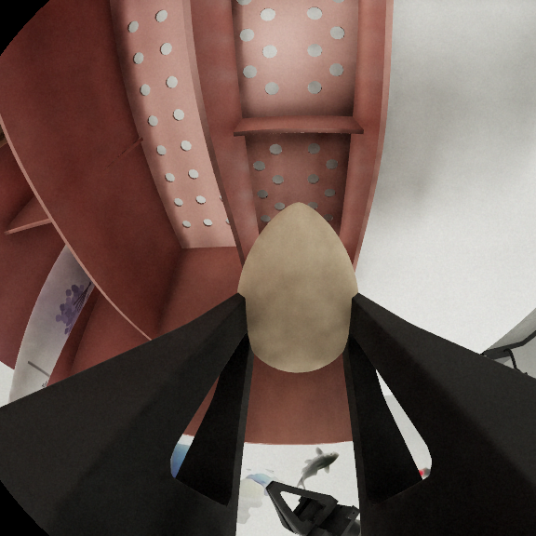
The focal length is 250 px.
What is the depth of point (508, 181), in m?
0.11
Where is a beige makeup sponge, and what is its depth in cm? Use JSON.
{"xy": [285, 272], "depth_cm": 5.8}
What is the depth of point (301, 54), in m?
0.07
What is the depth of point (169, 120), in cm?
9.1
